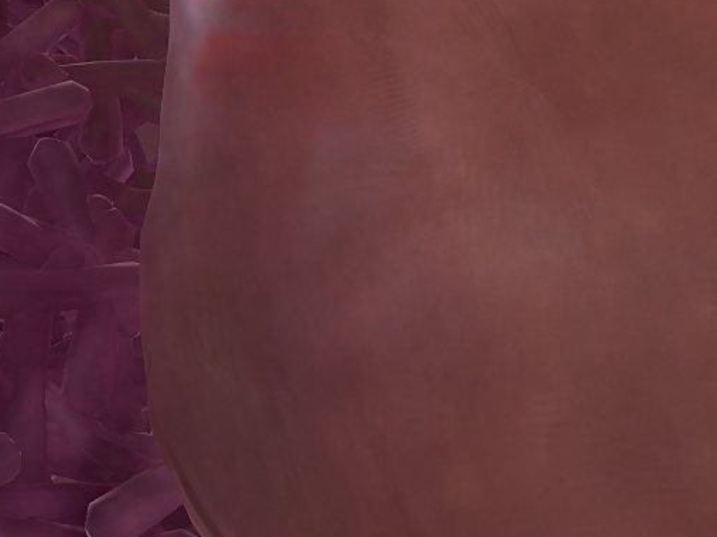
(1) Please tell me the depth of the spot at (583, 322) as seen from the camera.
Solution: roughly 31.9 cm
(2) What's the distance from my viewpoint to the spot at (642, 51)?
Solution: roughly 34.6 cm
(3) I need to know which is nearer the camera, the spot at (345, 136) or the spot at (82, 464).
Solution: the spot at (345, 136)
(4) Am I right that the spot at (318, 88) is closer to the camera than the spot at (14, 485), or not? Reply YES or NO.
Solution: YES
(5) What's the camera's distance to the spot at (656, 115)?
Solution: roughly 33.6 cm
